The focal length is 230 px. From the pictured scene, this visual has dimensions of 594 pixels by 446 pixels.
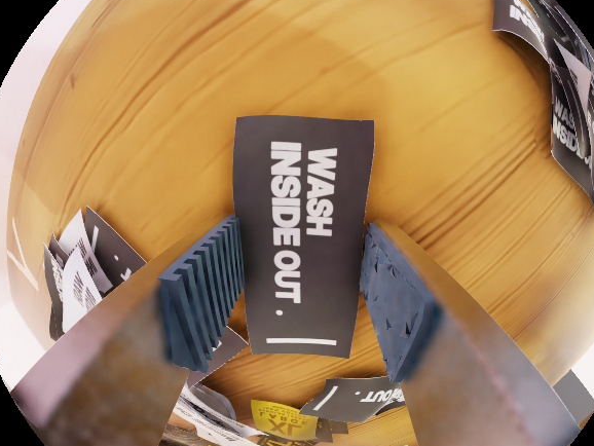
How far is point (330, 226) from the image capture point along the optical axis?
0.227 feet

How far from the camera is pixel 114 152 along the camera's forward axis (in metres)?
0.07

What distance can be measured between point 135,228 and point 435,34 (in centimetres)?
12.8

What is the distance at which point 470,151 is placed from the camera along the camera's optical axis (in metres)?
0.06

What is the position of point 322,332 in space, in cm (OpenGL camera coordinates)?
(0.9, -4.1, -8.2)

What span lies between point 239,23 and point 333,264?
8.4 centimetres

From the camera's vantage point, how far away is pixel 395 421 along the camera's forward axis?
10.9 cm

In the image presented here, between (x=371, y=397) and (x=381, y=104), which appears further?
(x=371, y=397)

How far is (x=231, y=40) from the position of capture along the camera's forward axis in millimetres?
56

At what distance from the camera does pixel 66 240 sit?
80mm

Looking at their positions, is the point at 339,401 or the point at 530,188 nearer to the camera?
the point at 530,188

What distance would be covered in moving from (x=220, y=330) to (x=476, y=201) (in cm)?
9.0

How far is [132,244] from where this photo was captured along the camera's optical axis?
7.9 centimetres

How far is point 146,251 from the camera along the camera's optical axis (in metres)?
0.08

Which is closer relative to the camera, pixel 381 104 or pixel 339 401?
pixel 381 104

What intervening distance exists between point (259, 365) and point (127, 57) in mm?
142

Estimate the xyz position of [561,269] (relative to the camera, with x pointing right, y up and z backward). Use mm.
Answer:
(151, -25, -69)
